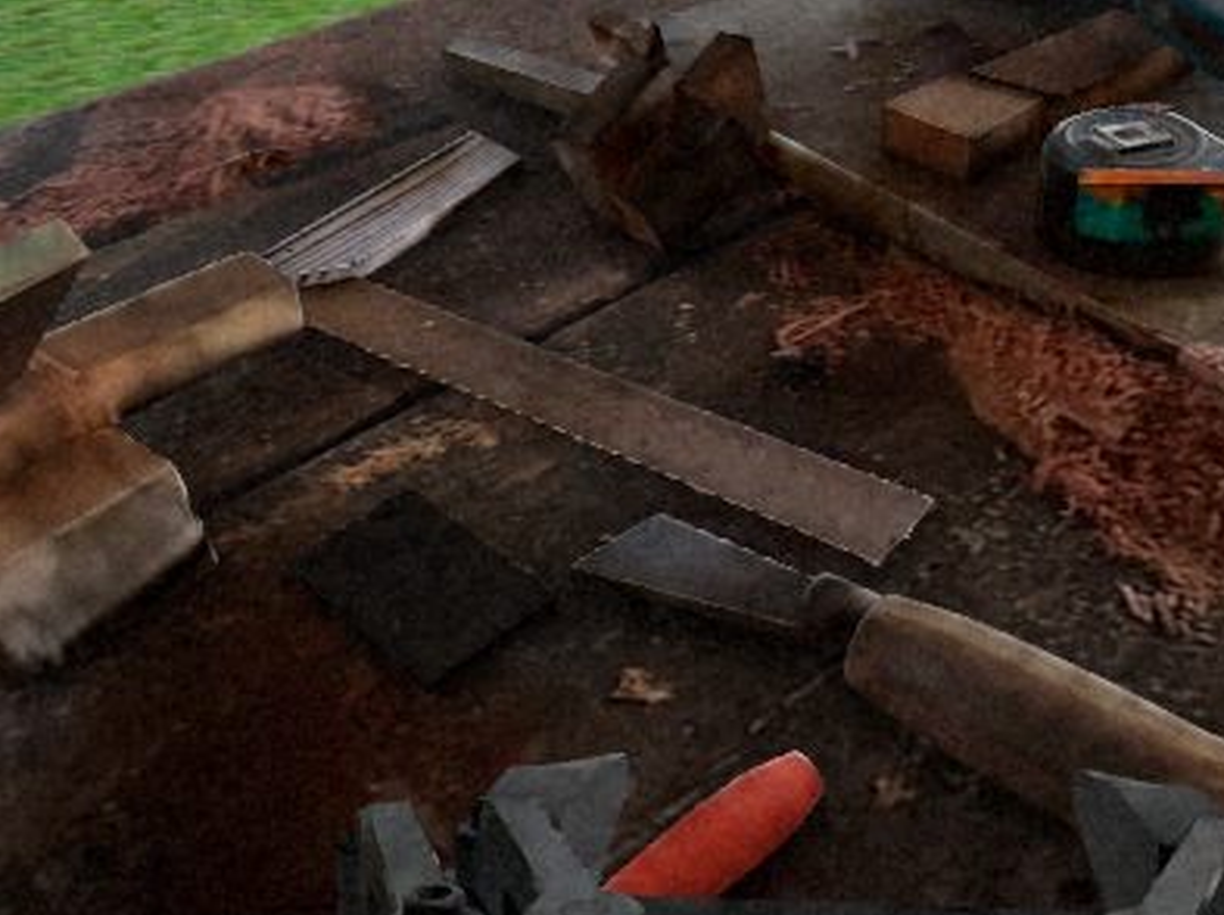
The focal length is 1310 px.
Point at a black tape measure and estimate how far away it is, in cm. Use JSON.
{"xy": [1172, 216], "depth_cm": 50.4}
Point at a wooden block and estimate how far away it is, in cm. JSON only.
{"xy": [957, 138], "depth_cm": 57.0}
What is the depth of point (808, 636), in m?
0.39
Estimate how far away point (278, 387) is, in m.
0.52
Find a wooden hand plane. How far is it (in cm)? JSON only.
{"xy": [66, 589], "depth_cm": 40.6}
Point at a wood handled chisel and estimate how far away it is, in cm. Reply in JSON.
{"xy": [985, 698], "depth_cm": 35.1}
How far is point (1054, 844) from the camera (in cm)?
35.7
